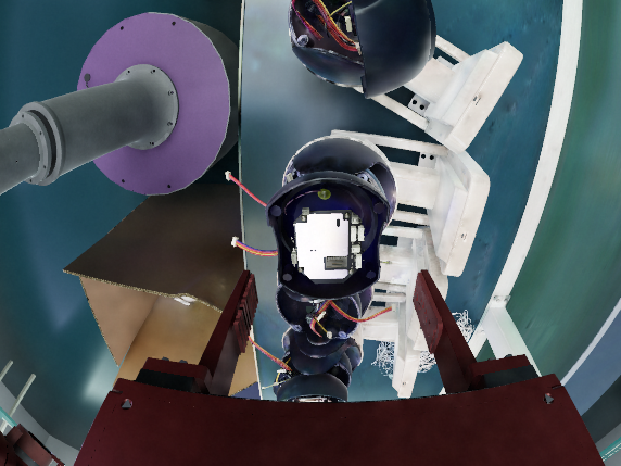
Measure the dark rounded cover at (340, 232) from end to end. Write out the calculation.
Actual size ≈ 8.9 cm
Opposite edges: (276, 245), (387, 223)
Size in pixels = √((387 - 276)² + (245 - 223)²) = 113 px
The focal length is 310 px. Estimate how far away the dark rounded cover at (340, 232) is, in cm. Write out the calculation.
Depth = focal length × actual size / size in pixels = 310 × 8.9 / 113 = 24.4 cm
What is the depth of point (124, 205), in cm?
123.1
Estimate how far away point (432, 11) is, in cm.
13.5
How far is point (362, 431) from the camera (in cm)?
7.6
